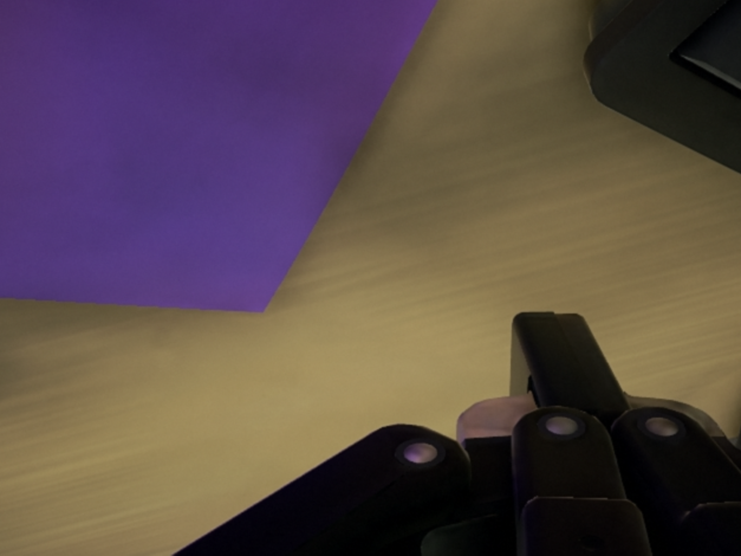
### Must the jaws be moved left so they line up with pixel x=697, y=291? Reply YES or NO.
NO

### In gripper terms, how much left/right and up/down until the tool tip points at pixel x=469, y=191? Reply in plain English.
Correction is 0.3 in left and 0.7 in up.

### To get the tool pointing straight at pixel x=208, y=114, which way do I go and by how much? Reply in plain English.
Jog 2.2 in left and 1.6 in up.

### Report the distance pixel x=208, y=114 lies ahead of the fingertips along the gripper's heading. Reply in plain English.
About 0.5 in.

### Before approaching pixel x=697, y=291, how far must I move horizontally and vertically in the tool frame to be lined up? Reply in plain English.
Shift 2.3 in right and 0.9 in down.

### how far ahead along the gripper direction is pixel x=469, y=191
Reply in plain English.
1.8 in ahead.

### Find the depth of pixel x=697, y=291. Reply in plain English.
10.3 in, roughly.

